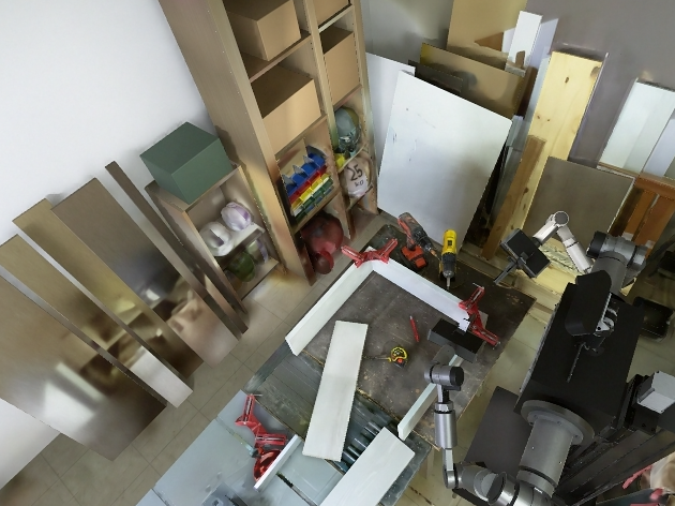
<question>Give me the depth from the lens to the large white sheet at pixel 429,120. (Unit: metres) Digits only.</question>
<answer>2.48</answer>
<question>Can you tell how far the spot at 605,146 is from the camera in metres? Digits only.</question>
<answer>2.20</answer>
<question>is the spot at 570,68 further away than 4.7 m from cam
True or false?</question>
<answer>False</answer>
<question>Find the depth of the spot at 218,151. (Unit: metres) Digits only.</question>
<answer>2.12</answer>
